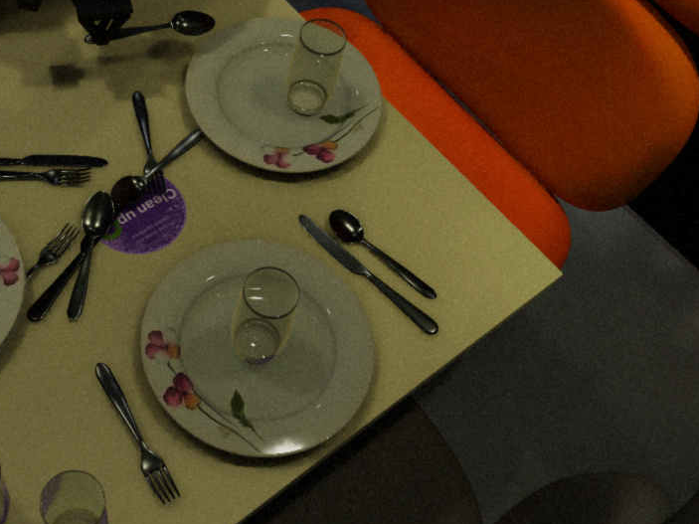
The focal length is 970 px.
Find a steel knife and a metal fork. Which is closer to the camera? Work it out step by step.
Steel knife: at (345, 259), depth ~ 122.7 cm
Metal fork: at (104, 377), depth ~ 111.0 cm
Depths: 111.0 < 122.7
Closer: metal fork
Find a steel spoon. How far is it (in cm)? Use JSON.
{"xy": [203, 22], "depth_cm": 133.3}
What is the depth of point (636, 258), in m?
2.21
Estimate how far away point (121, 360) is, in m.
1.13
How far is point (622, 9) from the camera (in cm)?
144.5
